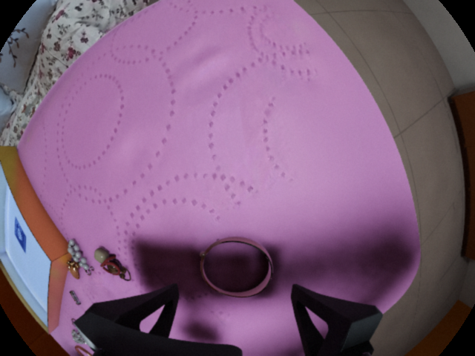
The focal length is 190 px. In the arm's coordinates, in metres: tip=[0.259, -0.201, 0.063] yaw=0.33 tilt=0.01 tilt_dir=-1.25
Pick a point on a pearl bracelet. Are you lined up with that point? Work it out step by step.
Pearl bracelet: at (71, 244)
Spot straight below the gripper: (235, 271)
Offset right in the picture ≈ -0.195 m
Offset up in the picture ≈ 0.007 m
Picture right, in the arm's axes = (cos(yaw), sin(yaw)) = (cos(0.33), sin(0.33)) = (0.946, 0.324)
Picture up, in the arm's axes = (-sin(yaw), cos(yaw)) = (-0.324, 0.946)
Move = offset right · picture right + offset up · picture up = -0.195 · (0.946, 0.324) + 0.007 · (-0.324, 0.946) = (-0.187, -0.057) m
Goal = tip + move = (0.259, -0.201) + (-0.187, -0.057) = (0.072, -0.258) m
Distance to move = √((-0.187)² + (-0.057)²) = 0.195 m
Lined up (within 0.02 m)? 0.195 ≥ 0.02, so no
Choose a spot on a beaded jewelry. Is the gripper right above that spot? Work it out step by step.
Beaded jewelry: at (112, 268)
Spot straight below the gripper: (235, 271)
Offset right in the picture ≈ -0.126 m
Offset up in the picture ≈ -0.007 m
Picture right, in the arm's axes = (cos(yaw), sin(yaw)) = (cos(0.33), sin(0.33)) = (0.946, 0.324)
Picture up, in the arm's axes = (-sin(yaw), cos(yaw)) = (-0.324, 0.946)
Move = offset right · picture right + offset up · picture up = -0.126 · (0.946, 0.324) + (-0.007) · (-0.324, 0.946) = (-0.117, -0.047) m
Goal = tip + move = (0.259, -0.201) + (-0.117, -0.047) = (0.142, -0.248) m
Distance to move = √((-0.117)² + (-0.047)²) = 0.126 m
Lined up (within 0.02 m)? 0.126 ≥ 0.02, so no
